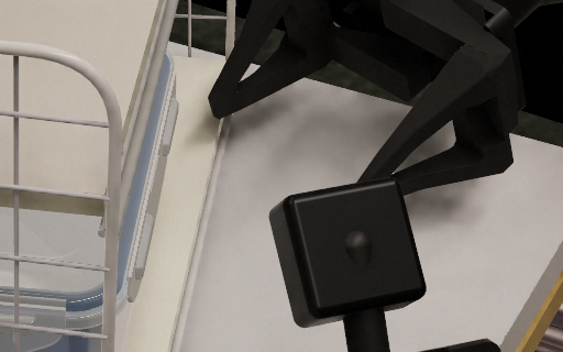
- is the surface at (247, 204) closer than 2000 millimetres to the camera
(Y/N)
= Y
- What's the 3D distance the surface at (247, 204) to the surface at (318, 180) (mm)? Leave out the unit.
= 39
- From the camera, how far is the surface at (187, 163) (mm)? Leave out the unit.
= 1034
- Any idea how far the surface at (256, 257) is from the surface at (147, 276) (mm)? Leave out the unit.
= 60
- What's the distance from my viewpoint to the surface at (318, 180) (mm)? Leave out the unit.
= 1052
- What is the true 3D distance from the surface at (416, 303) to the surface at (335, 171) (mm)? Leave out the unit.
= 104
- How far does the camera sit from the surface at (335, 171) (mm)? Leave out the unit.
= 1060
